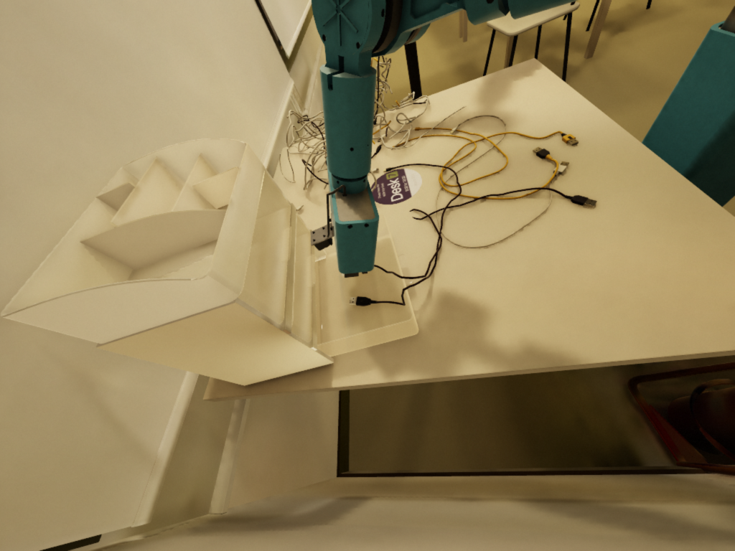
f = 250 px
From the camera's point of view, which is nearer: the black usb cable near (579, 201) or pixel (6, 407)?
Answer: Of the black usb cable near (579, 201) and pixel (6, 407), the camera is closer to pixel (6, 407).
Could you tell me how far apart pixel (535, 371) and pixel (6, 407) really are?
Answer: The real-world distance between pixel (535, 371) and pixel (6, 407) is approximately 564 mm.
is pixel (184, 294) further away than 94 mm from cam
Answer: yes
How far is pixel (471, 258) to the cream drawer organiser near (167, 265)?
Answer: The distance of pixel (471, 258) from the cream drawer organiser near (167, 265) is about 423 mm.
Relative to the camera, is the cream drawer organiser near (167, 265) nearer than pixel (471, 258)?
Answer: yes
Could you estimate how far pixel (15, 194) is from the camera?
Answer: Relative to the camera, pixel (15, 194) sits at a depth of 270 mm.
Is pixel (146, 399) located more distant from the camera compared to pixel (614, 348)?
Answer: yes
